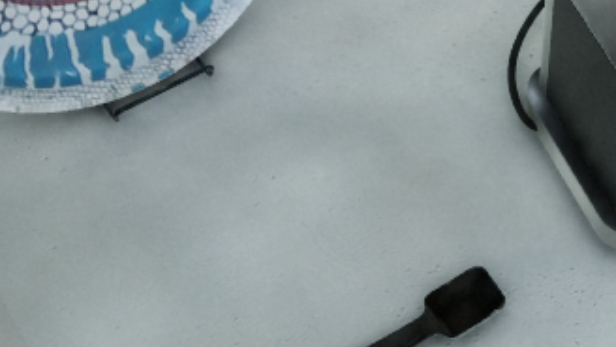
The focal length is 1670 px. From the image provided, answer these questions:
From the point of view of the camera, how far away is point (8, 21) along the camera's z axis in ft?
4.43

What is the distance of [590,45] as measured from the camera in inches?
46.69

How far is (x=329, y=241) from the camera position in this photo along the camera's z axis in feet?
4.32

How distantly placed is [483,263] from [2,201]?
15.41 inches

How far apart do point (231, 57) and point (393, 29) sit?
0.14 metres

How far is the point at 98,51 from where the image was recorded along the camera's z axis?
4.570 ft

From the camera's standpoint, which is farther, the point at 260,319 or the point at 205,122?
the point at 205,122

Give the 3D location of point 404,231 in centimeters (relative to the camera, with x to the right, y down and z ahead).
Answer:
(7.6, 4.6, 131.8)

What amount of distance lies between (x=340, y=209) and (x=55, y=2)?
0.937ft

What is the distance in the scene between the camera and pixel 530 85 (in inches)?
52.63

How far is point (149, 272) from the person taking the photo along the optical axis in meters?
1.31

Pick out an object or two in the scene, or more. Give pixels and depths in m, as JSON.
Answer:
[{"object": "power cord", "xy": [509, 70], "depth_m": 1.354}, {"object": "black handled utensil", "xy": [474, 301], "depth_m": 1.271}, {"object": "wire plate stand", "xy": [141, 100], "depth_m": 1.369}]

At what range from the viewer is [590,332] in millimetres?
1256

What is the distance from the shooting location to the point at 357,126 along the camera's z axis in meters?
1.38

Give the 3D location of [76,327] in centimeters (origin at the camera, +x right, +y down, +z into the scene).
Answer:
(-17.8, 11.8, 129.3)

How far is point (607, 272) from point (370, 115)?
0.787ft

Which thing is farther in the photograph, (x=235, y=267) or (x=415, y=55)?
(x=415, y=55)

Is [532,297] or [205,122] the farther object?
[205,122]
